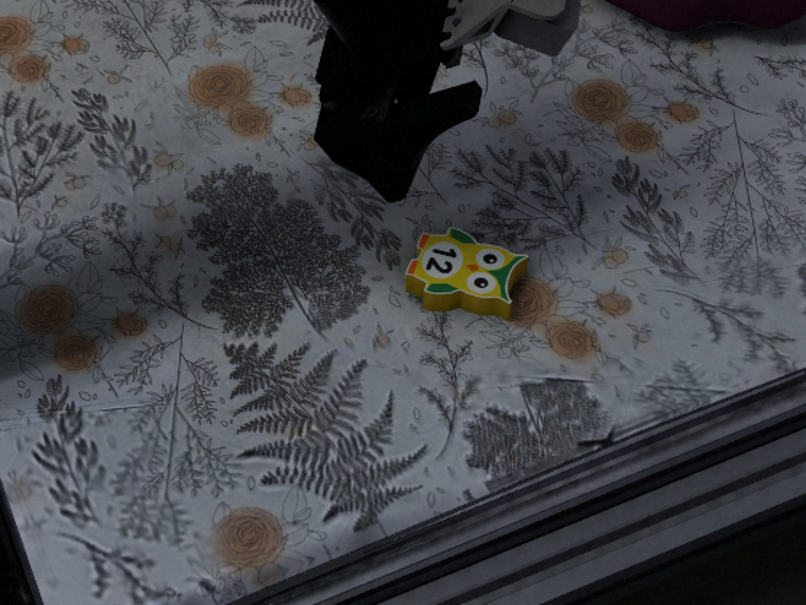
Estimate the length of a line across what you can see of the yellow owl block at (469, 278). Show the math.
Real size ≈ 6.5 cm
Edges: (413, 259), (509, 292)
Apparent size = √((509 - 413)² + (292 - 259)²) = 102 px
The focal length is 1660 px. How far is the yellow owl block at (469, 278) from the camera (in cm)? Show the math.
Distance = focal length · real size / apparent size = 1660 · 6.5 / 102 = 105.8 cm
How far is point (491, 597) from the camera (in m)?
0.98
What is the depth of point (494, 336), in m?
1.04
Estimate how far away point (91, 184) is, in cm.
114.2
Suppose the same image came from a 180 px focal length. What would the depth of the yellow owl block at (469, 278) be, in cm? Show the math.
Distance = focal length · real size / apparent size = 180 · 6.5 / 102 = 11.5 cm
